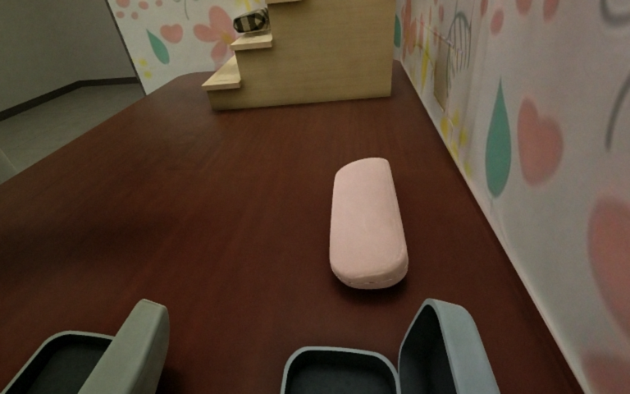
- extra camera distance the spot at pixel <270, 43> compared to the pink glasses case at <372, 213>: 10 inches
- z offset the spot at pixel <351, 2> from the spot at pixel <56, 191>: 4 inches
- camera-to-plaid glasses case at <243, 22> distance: 21 inches
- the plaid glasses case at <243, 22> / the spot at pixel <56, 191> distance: 16 inches
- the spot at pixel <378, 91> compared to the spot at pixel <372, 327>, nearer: The spot at pixel <372, 327>
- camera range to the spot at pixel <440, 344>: 6 inches
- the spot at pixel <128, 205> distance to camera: 14 inches
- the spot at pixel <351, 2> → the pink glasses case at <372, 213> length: 16 inches
